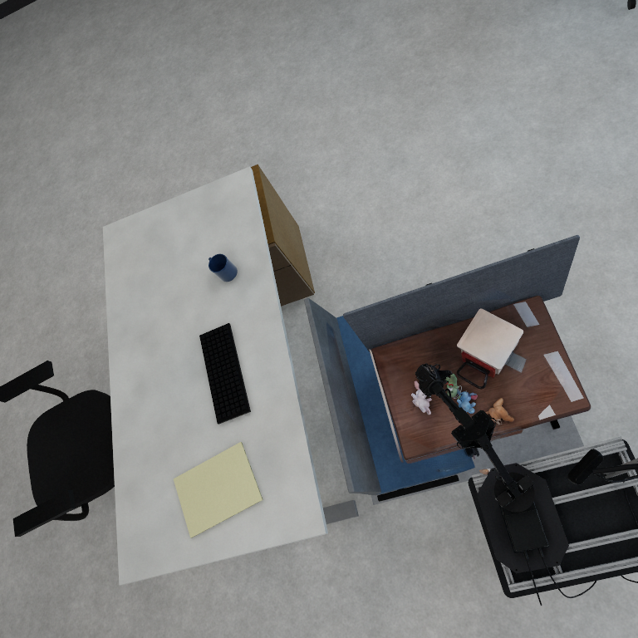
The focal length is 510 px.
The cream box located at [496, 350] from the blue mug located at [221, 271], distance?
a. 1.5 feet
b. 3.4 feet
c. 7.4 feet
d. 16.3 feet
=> b
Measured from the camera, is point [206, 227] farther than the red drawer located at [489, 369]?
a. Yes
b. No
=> a
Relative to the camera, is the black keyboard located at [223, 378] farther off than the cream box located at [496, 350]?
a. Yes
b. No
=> a
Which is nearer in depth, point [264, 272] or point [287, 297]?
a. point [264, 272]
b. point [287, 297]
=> a
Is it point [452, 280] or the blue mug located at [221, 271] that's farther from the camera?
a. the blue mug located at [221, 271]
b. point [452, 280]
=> a
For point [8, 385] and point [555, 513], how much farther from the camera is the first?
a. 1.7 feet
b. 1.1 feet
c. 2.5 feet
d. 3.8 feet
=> c
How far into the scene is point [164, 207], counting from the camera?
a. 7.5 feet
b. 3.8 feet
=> a
